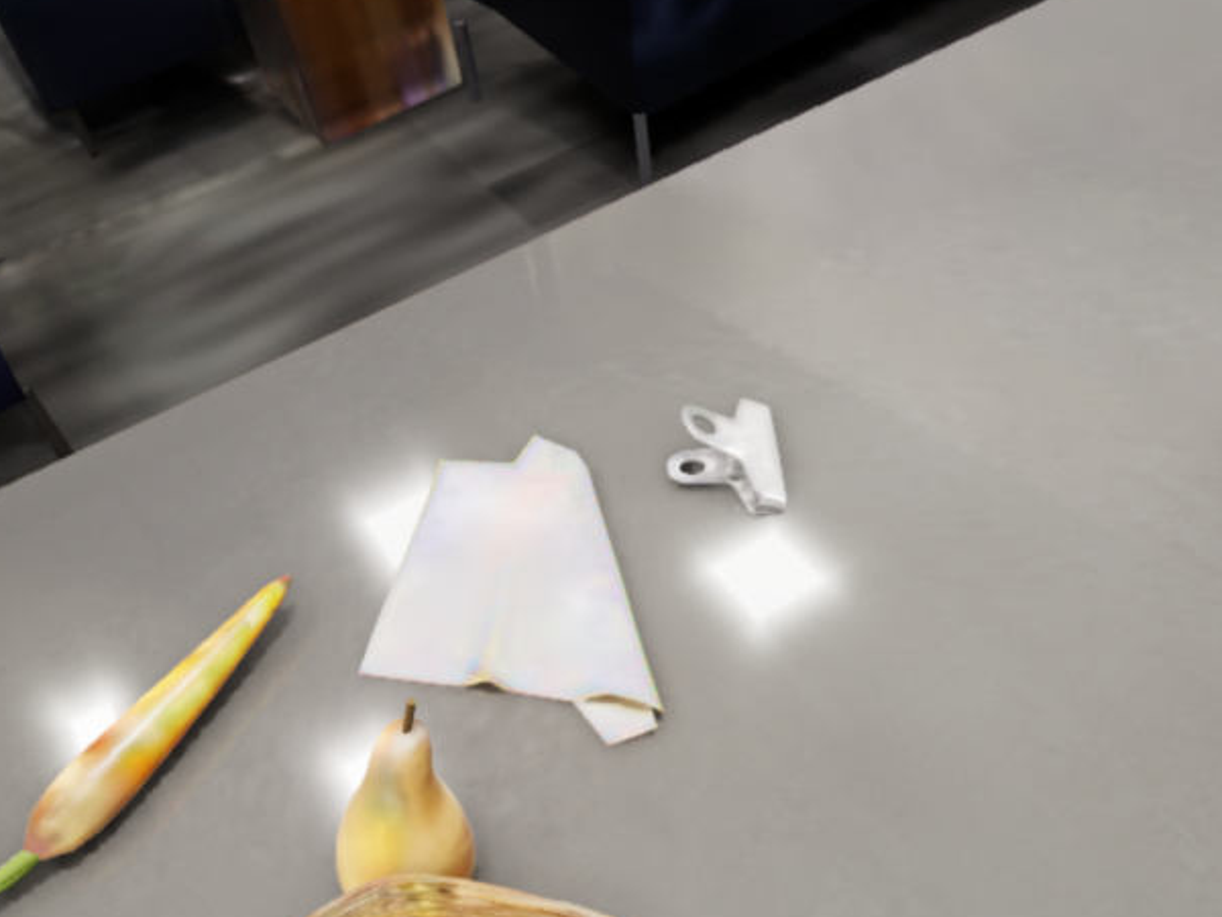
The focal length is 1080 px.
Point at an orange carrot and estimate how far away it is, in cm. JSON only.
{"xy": [58, 818], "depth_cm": 53.2}
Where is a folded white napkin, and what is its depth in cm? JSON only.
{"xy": [485, 553], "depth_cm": 64.0}
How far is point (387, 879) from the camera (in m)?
0.46
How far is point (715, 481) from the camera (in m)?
0.65
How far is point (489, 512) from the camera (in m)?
0.66
